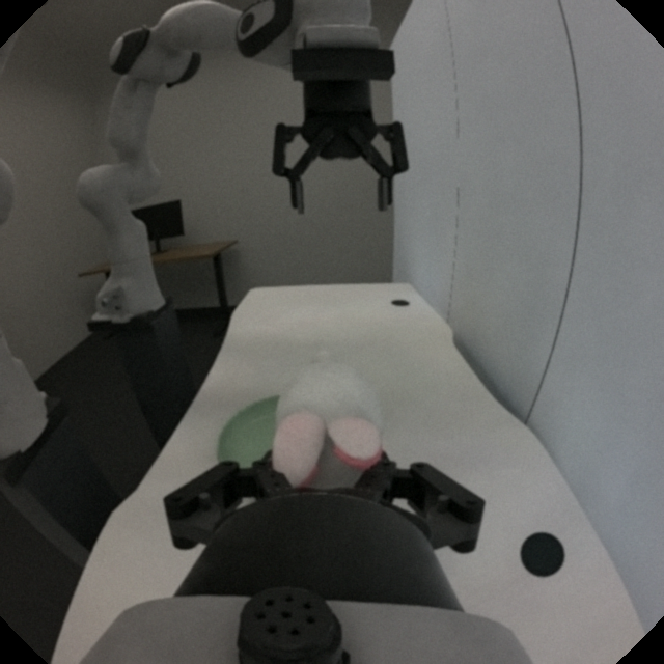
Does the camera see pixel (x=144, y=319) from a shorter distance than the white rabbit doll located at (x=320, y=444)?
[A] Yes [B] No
[B]
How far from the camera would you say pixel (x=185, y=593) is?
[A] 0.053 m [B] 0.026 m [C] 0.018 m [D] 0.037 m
[D]
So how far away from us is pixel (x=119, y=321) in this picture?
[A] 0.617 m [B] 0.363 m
[A]
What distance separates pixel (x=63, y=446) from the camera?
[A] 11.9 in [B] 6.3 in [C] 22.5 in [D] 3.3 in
[A]
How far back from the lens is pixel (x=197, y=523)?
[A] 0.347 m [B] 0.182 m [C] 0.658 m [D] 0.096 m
[D]
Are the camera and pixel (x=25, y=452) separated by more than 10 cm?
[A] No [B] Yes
[B]
